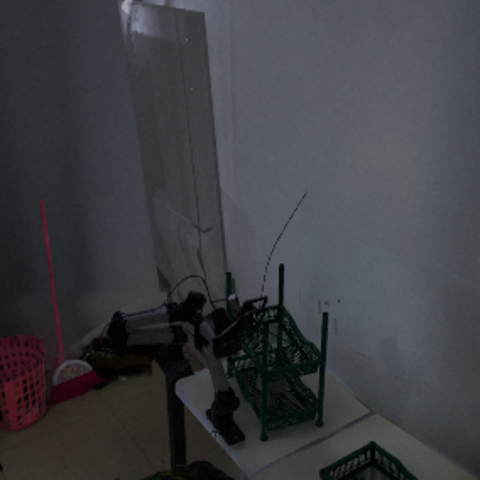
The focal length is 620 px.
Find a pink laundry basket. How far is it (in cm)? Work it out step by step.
Location: (14, 386)
Edges: (8, 336), (8, 428)
Span in pixels = 428 − 336 = 92 px
True span ≈ 47.2 cm
Depth = focal length × true span ÷ span in pixels = 620 × 47.2 ÷ 92 = 318.1 cm
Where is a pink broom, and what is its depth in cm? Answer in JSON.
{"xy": [66, 382], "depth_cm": 344.7}
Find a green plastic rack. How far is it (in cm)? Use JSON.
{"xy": [311, 367], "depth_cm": 225.4}
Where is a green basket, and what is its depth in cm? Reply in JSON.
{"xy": [372, 447], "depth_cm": 210.4}
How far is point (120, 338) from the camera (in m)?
2.45
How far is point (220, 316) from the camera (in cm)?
210.7
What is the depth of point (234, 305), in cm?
202.0
